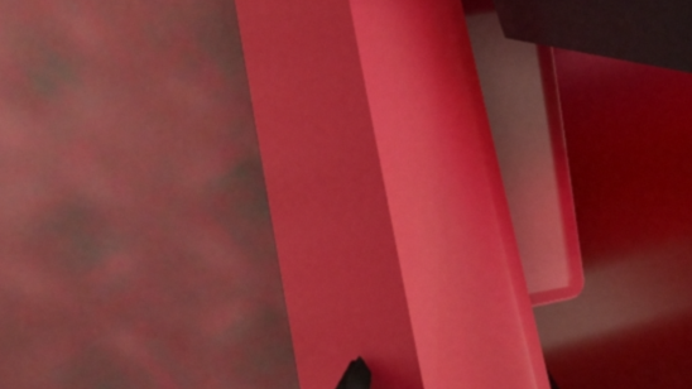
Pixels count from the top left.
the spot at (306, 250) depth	20.2cm.
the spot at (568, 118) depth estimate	21.1cm.
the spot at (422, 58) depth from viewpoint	15.6cm.
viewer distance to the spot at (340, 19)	16.0cm.
